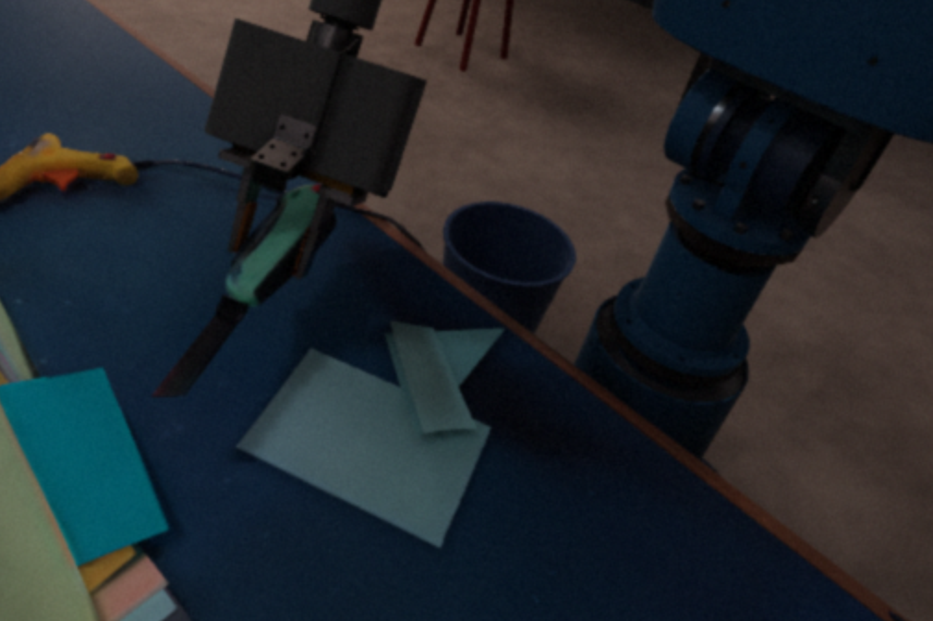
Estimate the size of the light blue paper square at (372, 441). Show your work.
Actual size ≈ 14.8 cm
Opposite edges: (275, 394), (465, 487)
Apparent size = √((465 − 275)² + (487 − 394)²) = 212 px
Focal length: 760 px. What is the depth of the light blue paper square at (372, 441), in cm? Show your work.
Depth = focal length × actual size ÷ apparent size = 760 × 14.8 ÷ 212 = 53.1 cm
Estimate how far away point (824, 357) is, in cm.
182.0
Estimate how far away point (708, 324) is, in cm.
71.3
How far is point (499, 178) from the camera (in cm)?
226.9
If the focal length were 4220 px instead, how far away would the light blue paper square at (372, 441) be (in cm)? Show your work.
Depth = focal length × actual size ÷ apparent size = 4220 × 14.8 ÷ 212 = 294.6 cm
